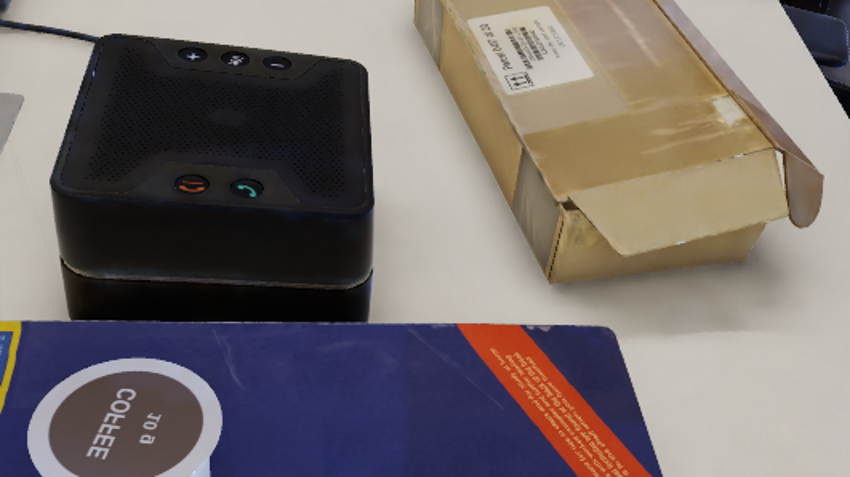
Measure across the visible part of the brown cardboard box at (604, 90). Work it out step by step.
Real size ≈ 14.9 cm
Edges: (483, 154), (705, 39)
Size in pixels = √((705 - 483)² + (154 - 39)²) = 250 px
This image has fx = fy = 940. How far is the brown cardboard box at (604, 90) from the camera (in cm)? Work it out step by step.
Distance = focal length · real size / size in pixels = 940 · 14.9 / 250 = 56.0 cm
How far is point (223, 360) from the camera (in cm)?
33.5
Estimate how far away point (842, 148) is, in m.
0.64
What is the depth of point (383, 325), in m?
0.36
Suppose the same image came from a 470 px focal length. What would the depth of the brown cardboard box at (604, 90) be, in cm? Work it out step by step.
Distance = focal length · real size / size in pixels = 470 · 14.9 / 250 = 28.0 cm
